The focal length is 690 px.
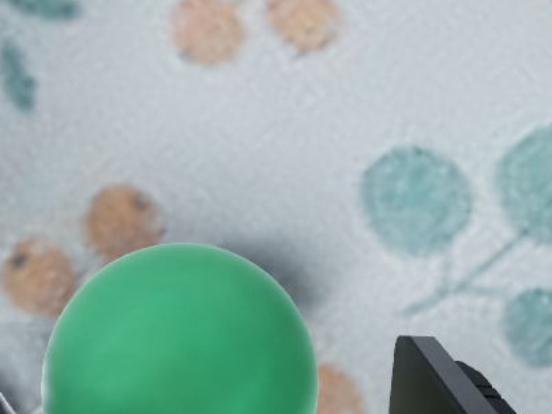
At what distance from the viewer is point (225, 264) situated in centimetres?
14.7

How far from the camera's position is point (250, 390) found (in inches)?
5.19

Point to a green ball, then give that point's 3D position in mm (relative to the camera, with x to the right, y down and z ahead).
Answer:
(218, 346), at (-11, 27, 131)

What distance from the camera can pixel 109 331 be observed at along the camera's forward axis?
13.3 centimetres

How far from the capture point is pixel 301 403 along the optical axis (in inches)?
5.58

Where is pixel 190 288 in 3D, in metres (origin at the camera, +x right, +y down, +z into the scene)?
(-0.017, 0.016, 0.137)

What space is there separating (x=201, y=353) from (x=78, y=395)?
0.026m

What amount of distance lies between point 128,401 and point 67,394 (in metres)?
0.015

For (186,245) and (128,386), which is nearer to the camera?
(128,386)

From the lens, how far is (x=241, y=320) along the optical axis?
0.446 ft

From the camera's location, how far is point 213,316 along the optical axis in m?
0.134

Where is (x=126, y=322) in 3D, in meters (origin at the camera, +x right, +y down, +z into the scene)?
(-0.029, 0.022, 0.133)

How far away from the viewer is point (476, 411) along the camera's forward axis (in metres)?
0.113

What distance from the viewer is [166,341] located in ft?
0.426

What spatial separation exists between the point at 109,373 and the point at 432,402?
5.9 cm
